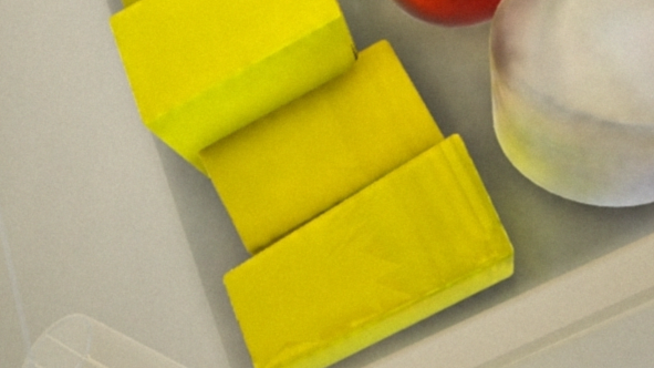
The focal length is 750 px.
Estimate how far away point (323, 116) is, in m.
0.16
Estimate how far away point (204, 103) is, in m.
0.15
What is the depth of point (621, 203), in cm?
15.8
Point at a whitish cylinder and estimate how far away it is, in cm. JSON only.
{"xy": [633, 39], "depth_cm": 12.6}
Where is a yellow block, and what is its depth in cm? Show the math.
Position in the image: (302, 314)
Opposite edges: (240, 326), (490, 200)
Span in the image = sqrt((490 - 240)**2 + (326 - 200)**2) = 280 px
Real span ~ 5.6 cm
Distance from the camera = focal length * real span / span in the image = 750 * 5.6 / 280 = 15.0 cm
